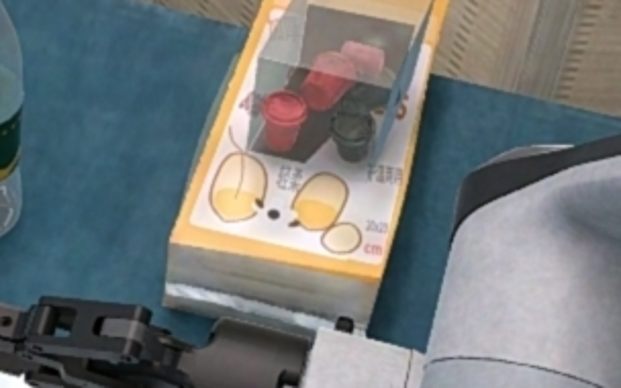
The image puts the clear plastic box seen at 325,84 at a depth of 111.2 centimetres.
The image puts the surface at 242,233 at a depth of 112.5 centimetres.
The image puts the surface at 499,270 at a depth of 79.2 centimetres.
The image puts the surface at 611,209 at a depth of 74.0 centimetres.
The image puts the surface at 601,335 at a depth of 77.9 centimetres.
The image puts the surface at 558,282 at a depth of 78.2 centimetres.
